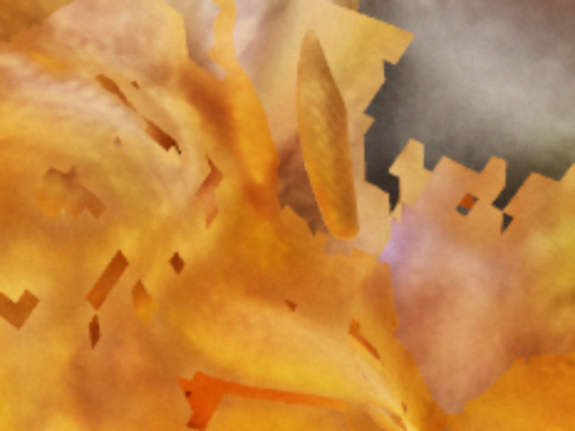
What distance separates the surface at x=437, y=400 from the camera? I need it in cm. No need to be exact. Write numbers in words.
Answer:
thirteen centimetres
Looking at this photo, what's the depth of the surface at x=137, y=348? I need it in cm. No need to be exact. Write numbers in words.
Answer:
ten centimetres
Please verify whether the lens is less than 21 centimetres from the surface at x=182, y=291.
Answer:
yes
